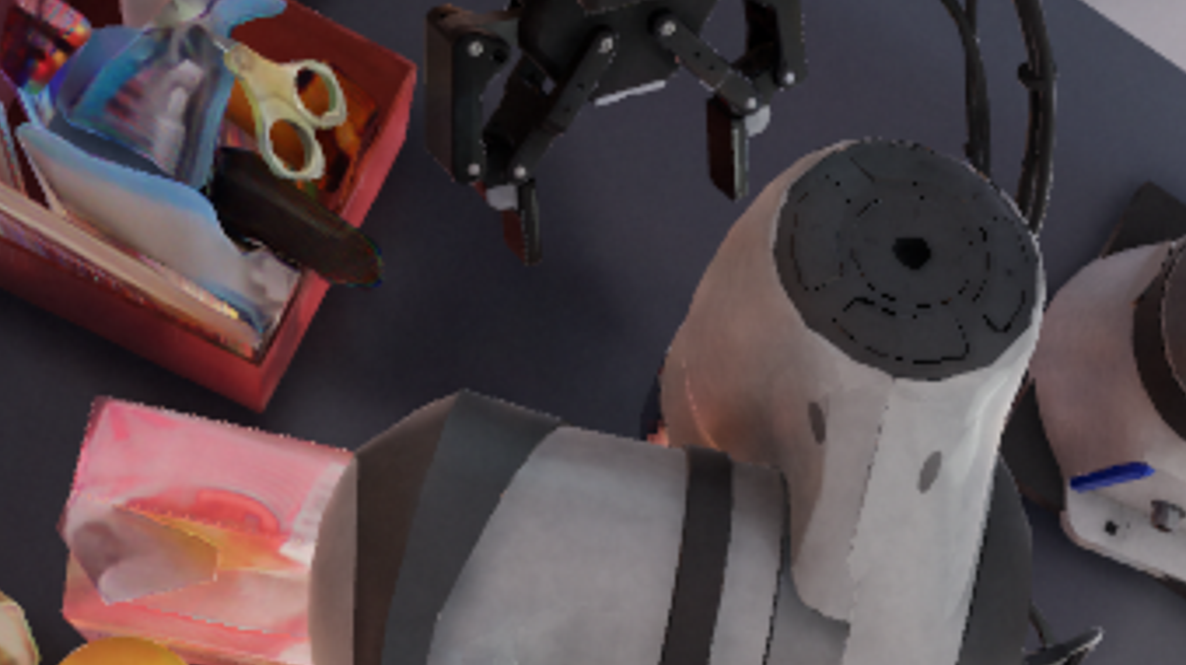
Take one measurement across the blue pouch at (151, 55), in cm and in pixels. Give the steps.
True span ~ 6.4 cm
Edges: (95, 30), (230, 91)
Span in the image = sqrt((230 - 95)**2 + (91 - 30)**2) = 148 px
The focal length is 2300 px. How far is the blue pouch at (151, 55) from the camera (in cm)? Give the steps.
Depth = focal length * true span / span in the image = 2300 * 6.4 / 148 = 99.5 cm
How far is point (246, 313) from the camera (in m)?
0.950
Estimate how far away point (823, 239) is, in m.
0.563
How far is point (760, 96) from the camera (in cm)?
89.6
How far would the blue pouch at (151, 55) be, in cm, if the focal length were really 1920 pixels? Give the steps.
Depth = focal length * true span / span in the image = 1920 * 6.4 / 148 = 83.0 cm
